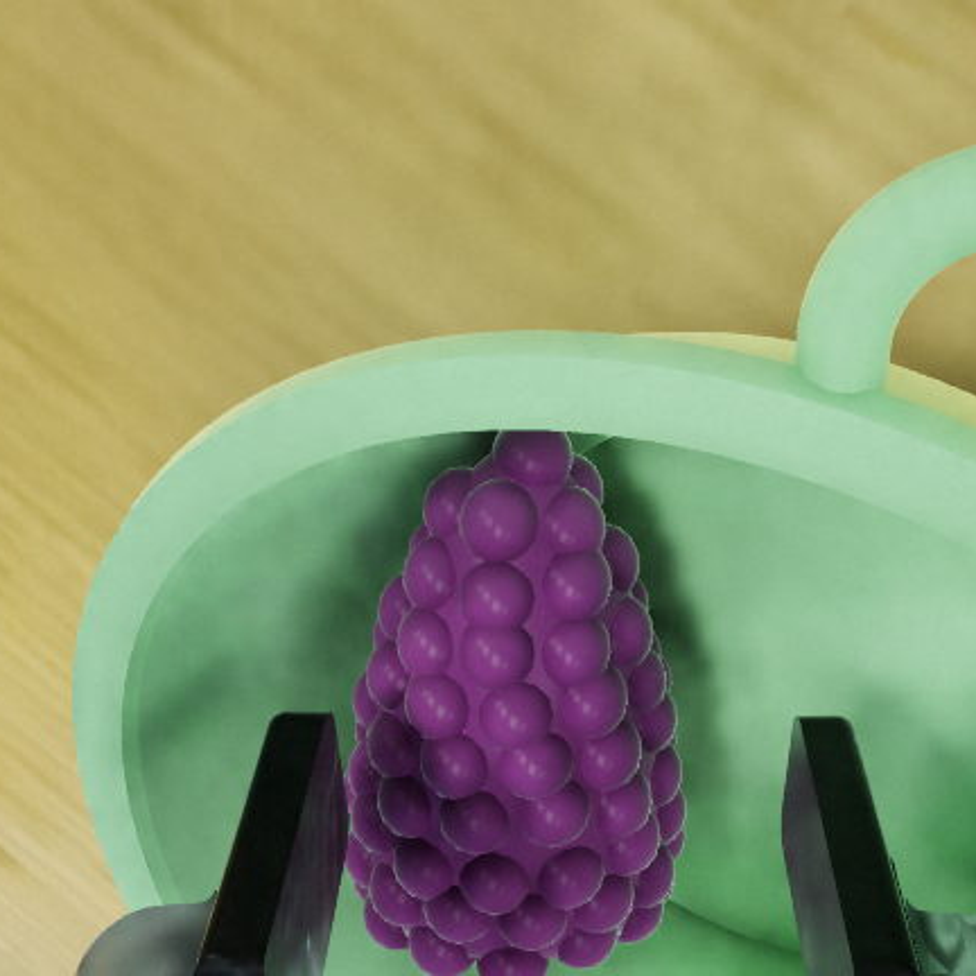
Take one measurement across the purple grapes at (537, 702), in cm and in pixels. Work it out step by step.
Real size ≈ 4.3 cm
Endpoints: (352, 702), (672, 702)
Apparent size = 672 − 352 = 320 px
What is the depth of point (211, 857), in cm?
16.8
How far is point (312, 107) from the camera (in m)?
0.158
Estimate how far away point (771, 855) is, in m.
0.186
